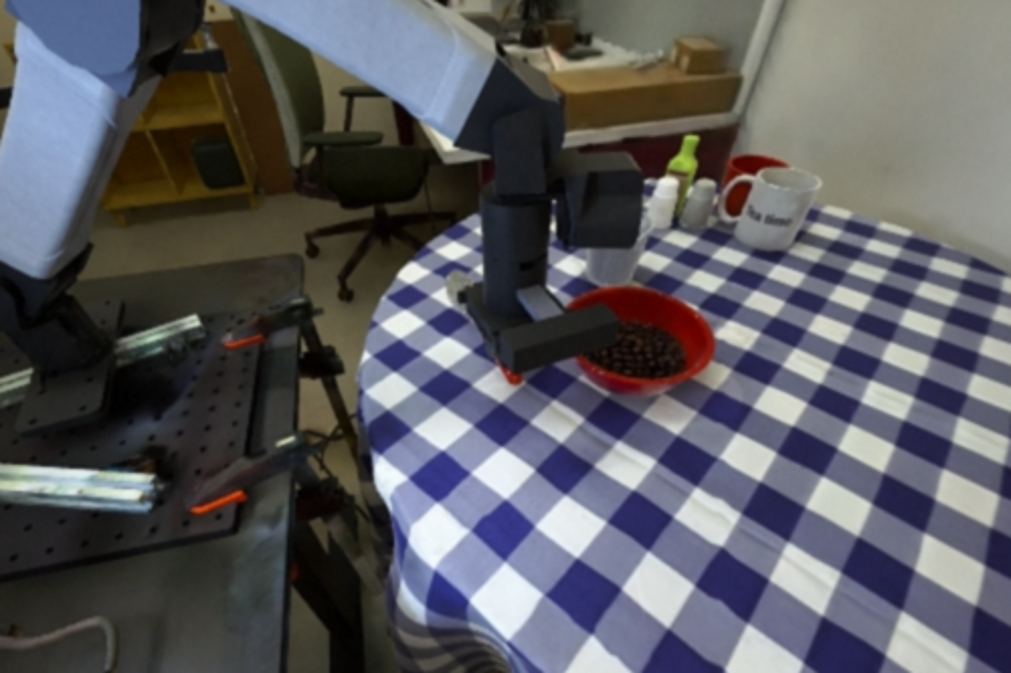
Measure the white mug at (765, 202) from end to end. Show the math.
True size ≈ 12.0 cm
Endpoints: (728, 184), (802, 221)
Size in pixels = sqrt((802 - 728)^2 + (221 - 184)^2) = 83 px
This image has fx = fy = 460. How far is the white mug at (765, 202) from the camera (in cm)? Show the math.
Depth = focal length * true size / size in pixels = 460 * 12.0 / 83 = 66.5 cm
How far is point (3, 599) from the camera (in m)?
0.354
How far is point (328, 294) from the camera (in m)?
1.948
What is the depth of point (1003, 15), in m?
0.700
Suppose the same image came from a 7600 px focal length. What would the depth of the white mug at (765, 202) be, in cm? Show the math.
Depth = focal length * true size / size in pixels = 7600 * 12.0 / 83 = 1098.8 cm
